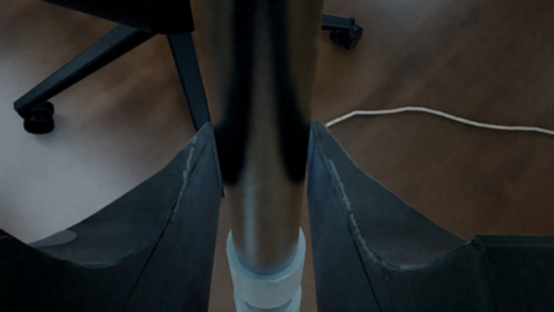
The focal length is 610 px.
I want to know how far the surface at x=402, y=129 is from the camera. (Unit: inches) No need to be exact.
46 in
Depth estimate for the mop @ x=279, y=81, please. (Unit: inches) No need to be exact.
4 in
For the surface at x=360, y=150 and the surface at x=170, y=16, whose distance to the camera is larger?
the surface at x=360, y=150
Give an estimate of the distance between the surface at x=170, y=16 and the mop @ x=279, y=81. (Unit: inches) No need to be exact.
24 in
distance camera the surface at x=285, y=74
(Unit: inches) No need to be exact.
4 in
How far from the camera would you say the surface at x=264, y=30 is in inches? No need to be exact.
4 in
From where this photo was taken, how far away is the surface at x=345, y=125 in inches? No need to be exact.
46 in
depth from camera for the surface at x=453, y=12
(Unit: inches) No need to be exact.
50 in
